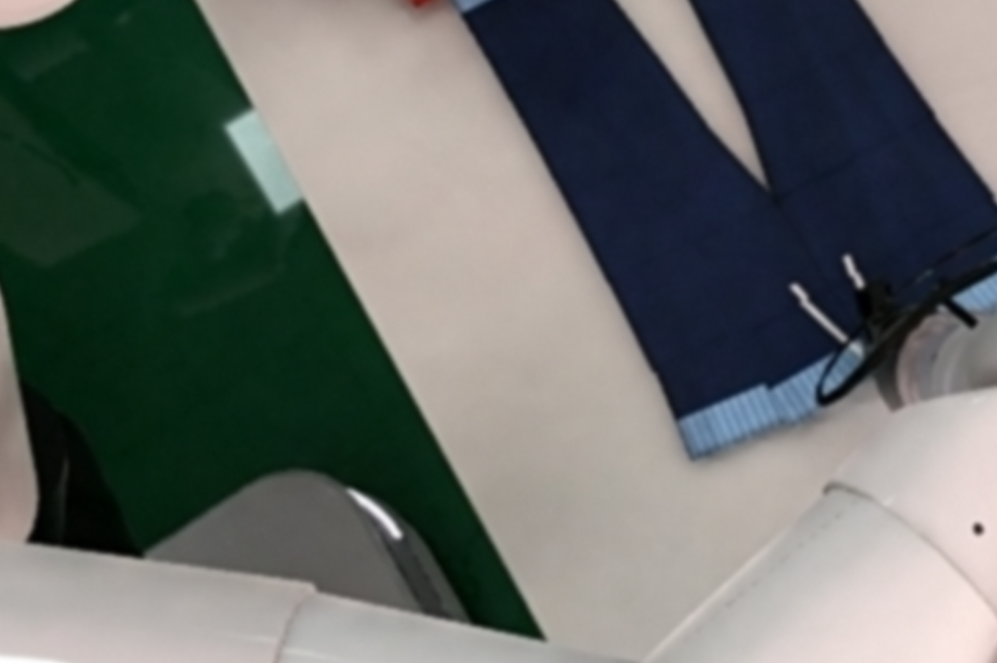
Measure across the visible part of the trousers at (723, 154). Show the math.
Physical size ≈ 29.3 cm
Edge pixels: (582, 232), (897, 59)
Size in the image = √((897 - 582)² + (232 - 59)²) = 359 px
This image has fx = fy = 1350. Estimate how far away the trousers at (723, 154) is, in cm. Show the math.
Distance = focal length · physical size / size in the image = 1350 · 29.3 / 359 = 110.2 cm
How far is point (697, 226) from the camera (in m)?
1.05
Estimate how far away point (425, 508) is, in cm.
173.0
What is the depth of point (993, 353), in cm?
50.1
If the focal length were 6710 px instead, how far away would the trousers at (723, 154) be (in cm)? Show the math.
Distance = focal length · physical size / size in the image = 6710 · 29.3 / 359 = 547.6 cm
